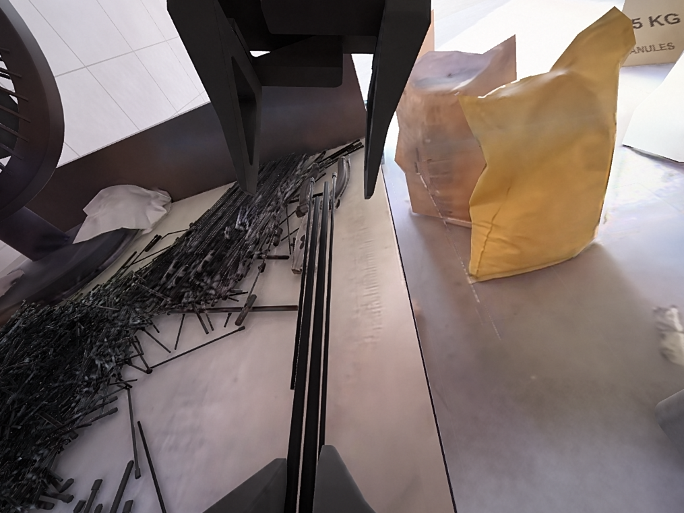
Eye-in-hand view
1. the spot at pixel column 239, row 158 or the black rod seen at column 308, row 469 nearer to camera
Closer: the black rod seen at column 308, row 469
2. the spot at pixel column 101, row 387 or the spot at pixel column 615, row 113 nearer to camera
Closer: the spot at pixel column 101, row 387
3. the spot at pixel column 48, row 125 or the spot at pixel column 1, row 460 nearer to camera
Closer: the spot at pixel column 1, row 460
4. the spot at pixel column 430, row 197 or the spot at pixel column 346, row 154 nearer to camera
Closer: the spot at pixel column 346, row 154
